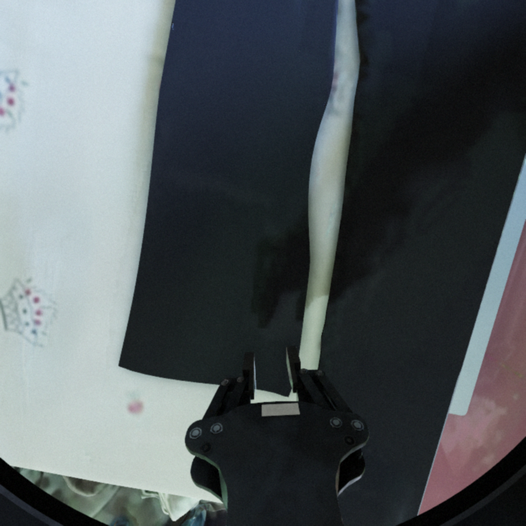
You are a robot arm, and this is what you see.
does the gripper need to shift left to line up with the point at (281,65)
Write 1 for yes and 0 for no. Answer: 0
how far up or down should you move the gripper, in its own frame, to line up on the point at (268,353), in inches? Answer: down 0.7
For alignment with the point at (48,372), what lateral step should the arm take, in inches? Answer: left 7.8
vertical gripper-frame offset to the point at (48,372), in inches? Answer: down 1.4
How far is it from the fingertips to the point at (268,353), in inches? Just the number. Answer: 1.3
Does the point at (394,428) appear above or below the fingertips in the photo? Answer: below
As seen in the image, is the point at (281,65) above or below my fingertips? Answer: above
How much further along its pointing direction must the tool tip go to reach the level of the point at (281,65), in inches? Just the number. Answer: 3.1
